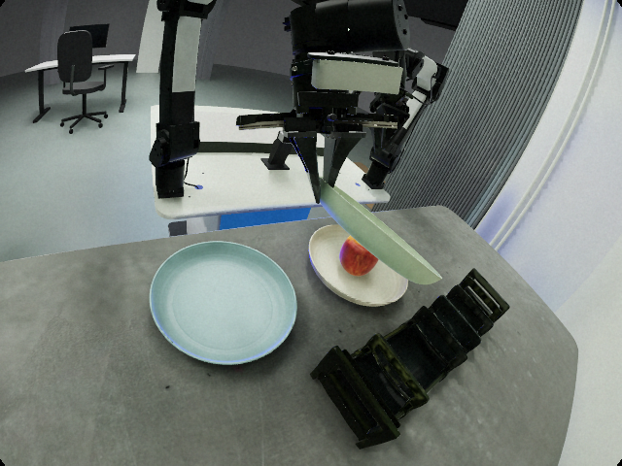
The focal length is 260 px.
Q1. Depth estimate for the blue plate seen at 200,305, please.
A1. 12.7 inches

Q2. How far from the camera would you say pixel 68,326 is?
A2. 8.7 inches

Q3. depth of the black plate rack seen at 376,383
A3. 11.9 inches

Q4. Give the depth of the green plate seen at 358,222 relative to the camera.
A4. 9.3 inches

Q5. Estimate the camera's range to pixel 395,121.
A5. 10.5 inches

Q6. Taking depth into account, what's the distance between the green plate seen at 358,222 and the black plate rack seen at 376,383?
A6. 8.8 inches

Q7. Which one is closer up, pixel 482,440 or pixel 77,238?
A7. Pixel 482,440

